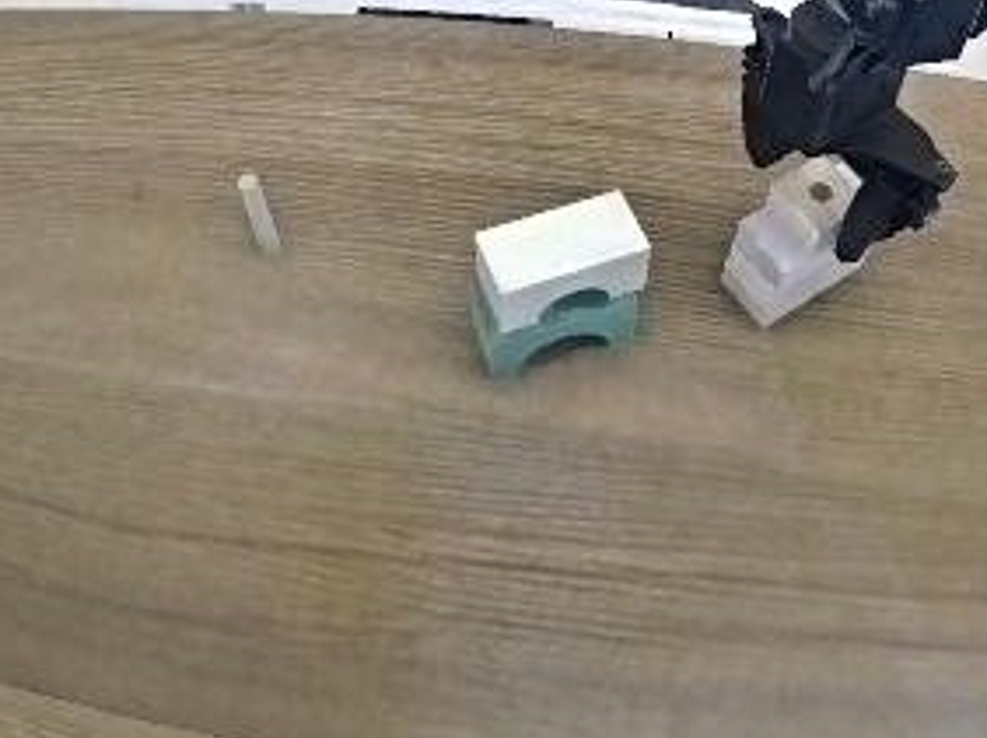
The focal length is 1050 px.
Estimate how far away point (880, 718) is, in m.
0.346
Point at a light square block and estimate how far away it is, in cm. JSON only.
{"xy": [820, 187], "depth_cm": 40.0}
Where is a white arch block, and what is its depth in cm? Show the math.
Position in the image: (554, 267)
Edges: (483, 285), (643, 233)
Apparent size = sqrt((643 - 483)^2 + (285 - 233)^2) = 168 px
Real size ≈ 6.4 cm
Distance = focal length * real size / apparent size = 1050 * 6.4 / 168 = 40.0 cm
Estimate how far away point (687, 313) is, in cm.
44.1
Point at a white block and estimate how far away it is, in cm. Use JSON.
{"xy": [771, 246], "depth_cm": 40.2}
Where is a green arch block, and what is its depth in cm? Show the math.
Position in the image: (582, 306)
Edges: (476, 332), (632, 332)
Apparent size = 632 - 476 = 156 px
Real size ≈ 6.6 cm
Distance = focal length * real size / apparent size = 1050 * 6.6 / 156 = 44.4 cm
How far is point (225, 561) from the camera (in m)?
0.396
